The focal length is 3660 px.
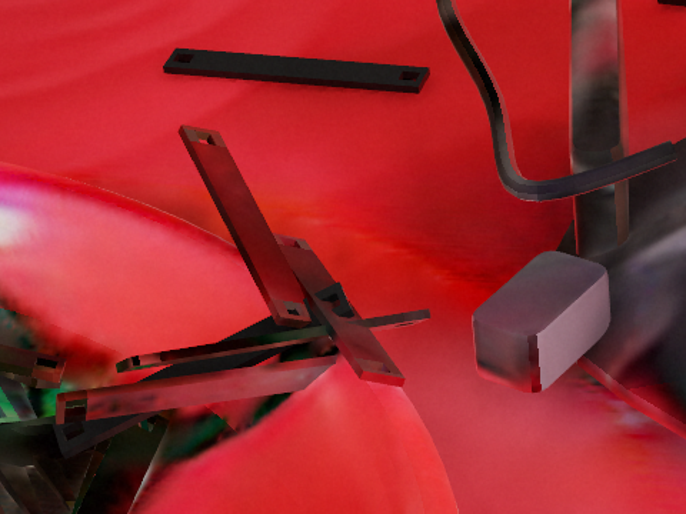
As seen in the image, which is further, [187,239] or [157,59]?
[157,59]

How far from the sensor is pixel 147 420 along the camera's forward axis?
0.61 meters

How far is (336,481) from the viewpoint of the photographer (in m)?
0.58

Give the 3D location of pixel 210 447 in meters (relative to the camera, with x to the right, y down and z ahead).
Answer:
(-0.022, 0.032, 0.608)

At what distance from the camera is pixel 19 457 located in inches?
23.94

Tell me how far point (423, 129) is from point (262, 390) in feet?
0.39

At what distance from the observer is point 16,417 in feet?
2.01

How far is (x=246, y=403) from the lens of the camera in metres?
0.61

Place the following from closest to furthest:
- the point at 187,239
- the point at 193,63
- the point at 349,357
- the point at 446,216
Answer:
the point at 349,357 → the point at 187,239 → the point at 446,216 → the point at 193,63

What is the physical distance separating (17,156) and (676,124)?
12.7 centimetres

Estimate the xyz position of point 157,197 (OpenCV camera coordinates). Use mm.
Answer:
(-35, -11, 687)

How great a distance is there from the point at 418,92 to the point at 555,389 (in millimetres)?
104

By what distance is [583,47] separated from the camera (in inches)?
25.13

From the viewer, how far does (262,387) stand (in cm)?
59.3

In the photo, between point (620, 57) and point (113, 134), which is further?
point (113, 134)

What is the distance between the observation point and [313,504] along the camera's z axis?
58.7cm

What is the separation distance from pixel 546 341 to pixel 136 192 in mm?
127
